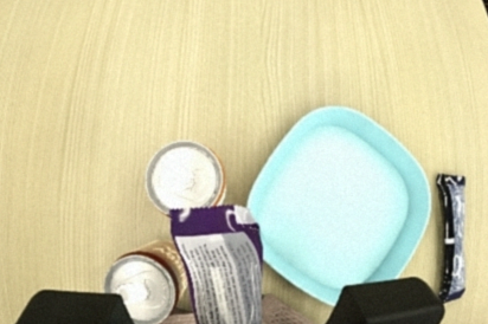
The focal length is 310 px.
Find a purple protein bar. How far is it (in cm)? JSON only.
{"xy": [212, 247], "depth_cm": 14.6}
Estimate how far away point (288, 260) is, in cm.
30.7
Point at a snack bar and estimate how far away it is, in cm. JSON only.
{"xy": [444, 185], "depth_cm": 30.2}
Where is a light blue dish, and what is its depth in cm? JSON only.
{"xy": [338, 216], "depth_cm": 30.6}
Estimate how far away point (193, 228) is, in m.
0.148
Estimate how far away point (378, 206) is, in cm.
30.7
